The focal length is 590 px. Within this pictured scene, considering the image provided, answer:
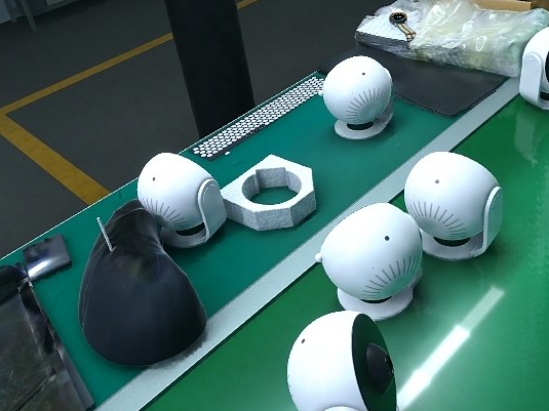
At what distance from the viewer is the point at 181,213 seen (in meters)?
0.769

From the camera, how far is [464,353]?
619mm

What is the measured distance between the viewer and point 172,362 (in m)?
0.658

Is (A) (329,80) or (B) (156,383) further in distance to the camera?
(A) (329,80)

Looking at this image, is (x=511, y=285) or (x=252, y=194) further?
(x=252, y=194)

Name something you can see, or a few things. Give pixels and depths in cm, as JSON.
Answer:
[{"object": "hexagonal block ring", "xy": [277, 168], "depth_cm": 88.3}]

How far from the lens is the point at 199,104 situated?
1.397 m

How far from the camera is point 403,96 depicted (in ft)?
3.491

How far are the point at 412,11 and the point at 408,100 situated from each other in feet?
1.027

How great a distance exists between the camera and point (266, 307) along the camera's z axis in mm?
711

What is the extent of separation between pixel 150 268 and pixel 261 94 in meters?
2.260

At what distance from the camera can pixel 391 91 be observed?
0.968m

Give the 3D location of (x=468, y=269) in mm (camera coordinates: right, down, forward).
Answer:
(233, 76, 713)

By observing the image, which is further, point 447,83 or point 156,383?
point 447,83

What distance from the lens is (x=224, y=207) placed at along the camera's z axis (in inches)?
32.27

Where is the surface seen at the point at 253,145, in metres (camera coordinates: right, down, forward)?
(-0.036, -0.105, 1.019)

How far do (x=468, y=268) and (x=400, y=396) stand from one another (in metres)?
0.201

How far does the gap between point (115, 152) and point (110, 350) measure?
2.051m
